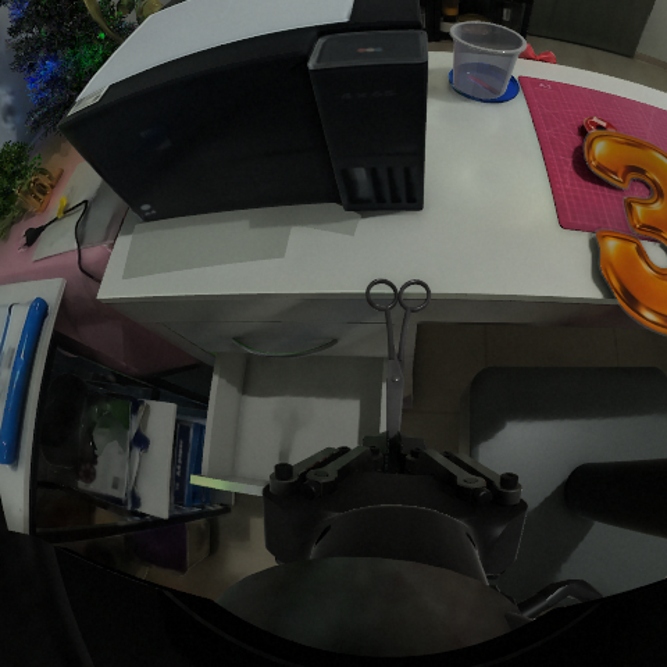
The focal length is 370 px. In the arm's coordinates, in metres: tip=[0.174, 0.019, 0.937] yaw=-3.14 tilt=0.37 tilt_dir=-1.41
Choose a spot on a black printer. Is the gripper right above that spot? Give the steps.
Black printer: pixel (284, 145)
Where the gripper would land: (404, 454)
Gap right in the image ≈ -0.107 m
Gap up in the image ≈ 0.238 m
Image right, in the arm's axes = (cos(yaw), sin(yaw)) = (cos(-3.14), sin(-3.14)) = (-1.000, -0.002)
Image up, in the arm's axes = (-sin(yaw), cos(yaw)) = (0.002, -1.000)
Move = gap right * image right + gap up * image up = -0.107 * (-1.000, -0.002) + 0.238 * (0.002, -1.000) = (0.107, -0.238) m
Target = tip + move = (0.174, 0.019) + (0.107, -0.238) = (0.281, -0.219) m
Distance to move = sqrt(0.107^2 + (-0.238)^2) = 0.261 m
Lined up (within 0.02 m)? 0.261 >= 0.02, so no
